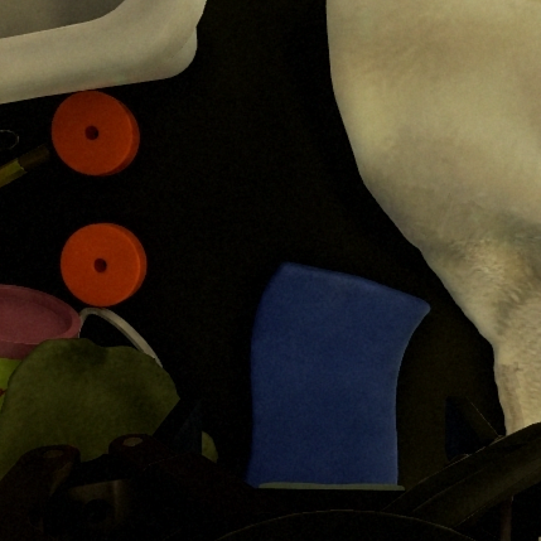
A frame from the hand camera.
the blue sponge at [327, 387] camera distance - 9 inches.
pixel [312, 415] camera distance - 9 inches.
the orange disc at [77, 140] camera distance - 9 inches.
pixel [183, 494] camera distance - 5 inches.
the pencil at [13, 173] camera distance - 9 inches.
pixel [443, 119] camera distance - 8 inches.
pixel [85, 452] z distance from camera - 8 inches.
